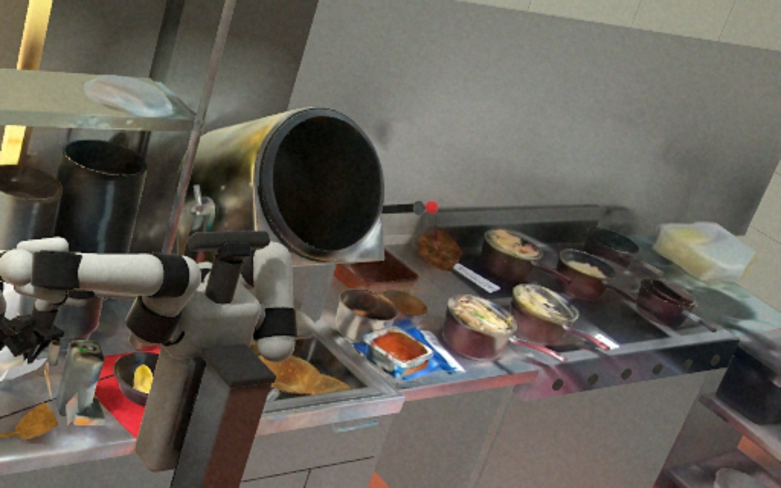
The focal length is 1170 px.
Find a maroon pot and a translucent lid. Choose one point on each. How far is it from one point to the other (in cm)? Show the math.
Maroon pot: at (481, 349), depth ≈ 361.9 cm
Translucent lid: at (148, 101), depth ≈ 293.7 cm
Offset in the image plane ≈ 112.1 cm
Depth offset = 361.9 - 293.7 = 68.2 cm
Distance = sqrt(offset in the image plane^2 + depth offset^2) = sqrt(112.1^2 + 68.2^2) = 131.2 cm
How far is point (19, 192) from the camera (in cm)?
307.2
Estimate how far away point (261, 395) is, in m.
2.36
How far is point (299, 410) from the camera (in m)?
3.03
